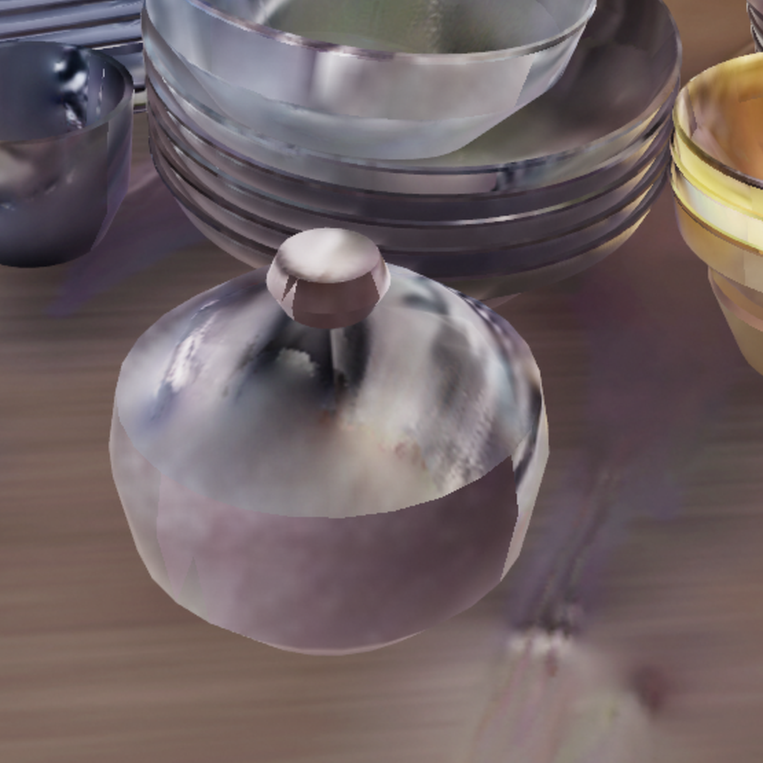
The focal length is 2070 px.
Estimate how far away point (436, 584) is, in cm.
63.9
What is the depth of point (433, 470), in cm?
62.5
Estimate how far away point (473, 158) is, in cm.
80.2
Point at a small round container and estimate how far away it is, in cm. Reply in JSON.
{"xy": [57, 189], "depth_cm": 83.1}
